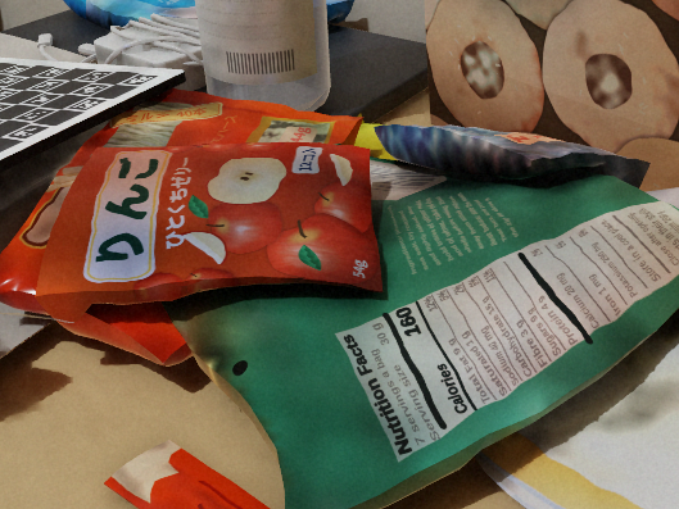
* **camera-to-pixel column 256, row 446 distance:** 32.7 centimetres
* **camera depth of the small red packet at column 188, row 482:** 30.5 centimetres
* **distance pixel column 408, row 353 to the dark blue packet at column 449, row 149:** 12.6 centimetres
* **deeper of the dark blue packet at column 449, row 149 and pixel column 489, row 496:** the dark blue packet at column 449, row 149
* **pixel column 408, row 353 distance from lens:** 31.4 centimetres
